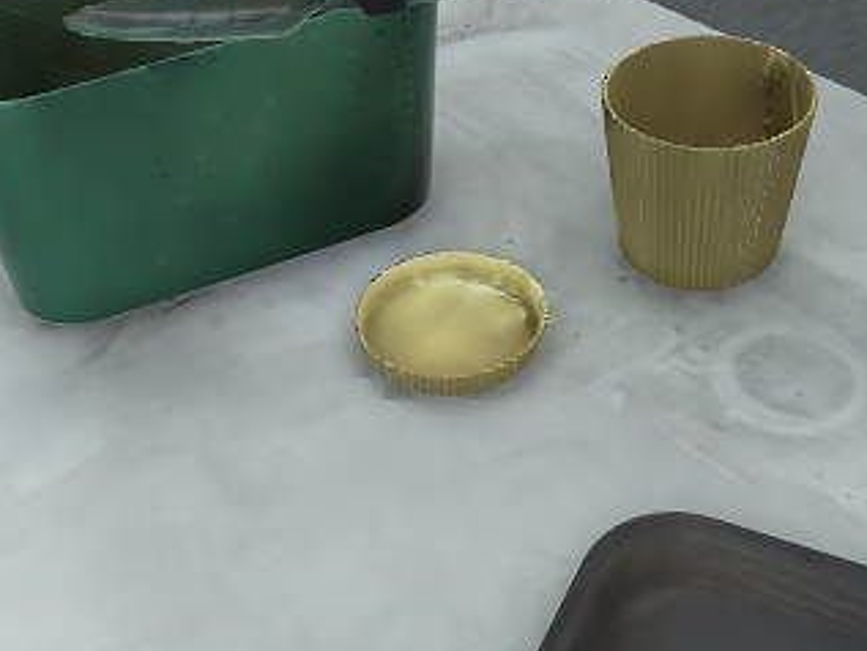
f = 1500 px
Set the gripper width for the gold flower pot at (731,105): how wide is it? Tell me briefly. roughly 86mm
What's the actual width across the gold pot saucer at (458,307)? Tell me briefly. roughly 93mm
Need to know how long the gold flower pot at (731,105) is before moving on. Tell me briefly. It's 125mm long.
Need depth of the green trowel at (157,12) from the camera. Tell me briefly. The camera is 572mm from the green trowel at (157,12).
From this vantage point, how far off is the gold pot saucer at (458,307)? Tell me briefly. It's about 732mm away.
